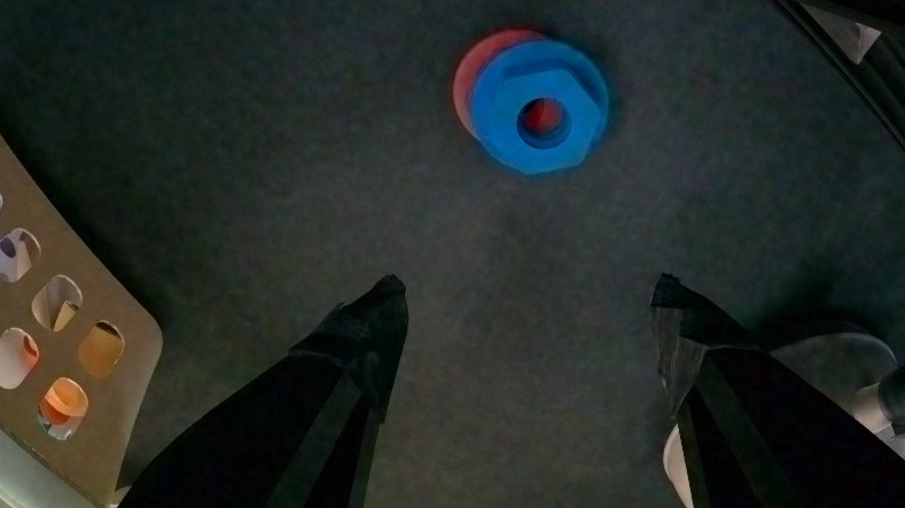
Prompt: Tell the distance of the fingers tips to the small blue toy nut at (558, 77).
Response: About 46 mm.

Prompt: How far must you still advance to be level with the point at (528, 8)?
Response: Estimated 70 mm.

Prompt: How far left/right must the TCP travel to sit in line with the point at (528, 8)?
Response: It's 1 mm to the right.

